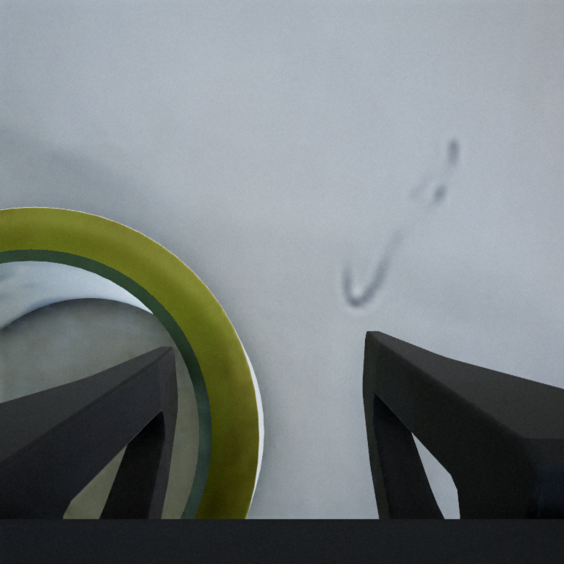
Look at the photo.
Work out how far the yellow tape roll at (35, 276) is from the camera's viewpoint.
A) 41.1 centimeters
B) 66.4 centimeters
C) 15.8 centimeters
D) 25.5 centimeters
C)
the depth at the spot at pixel (390, 18)?
A) 5.2 centimeters
B) 10.4 centimeters
C) 20.9 centimeters
C)
Depth to the spot at pixel (476, 102), please.
A) 20.3 centimeters
B) 43.3 centimeters
A)
Give me the depth of the spot at pixel (457, 26).
A) 9.8 centimeters
B) 20.8 centimeters
B)
